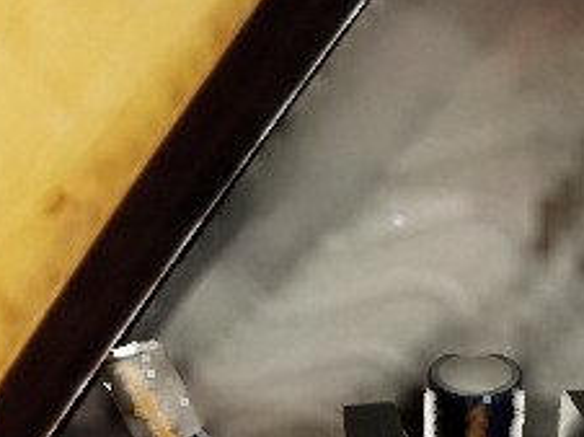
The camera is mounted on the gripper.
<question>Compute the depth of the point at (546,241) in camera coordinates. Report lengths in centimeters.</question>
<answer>16.9 cm</answer>
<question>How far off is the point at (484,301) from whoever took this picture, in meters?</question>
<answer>0.173 m</answer>
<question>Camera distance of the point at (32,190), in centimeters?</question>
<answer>17.9 cm</answer>
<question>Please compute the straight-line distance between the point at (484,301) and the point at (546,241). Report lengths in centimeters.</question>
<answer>1.2 cm</answer>
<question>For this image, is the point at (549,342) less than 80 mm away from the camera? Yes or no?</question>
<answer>No</answer>
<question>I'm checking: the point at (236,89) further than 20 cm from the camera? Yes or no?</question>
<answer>No</answer>
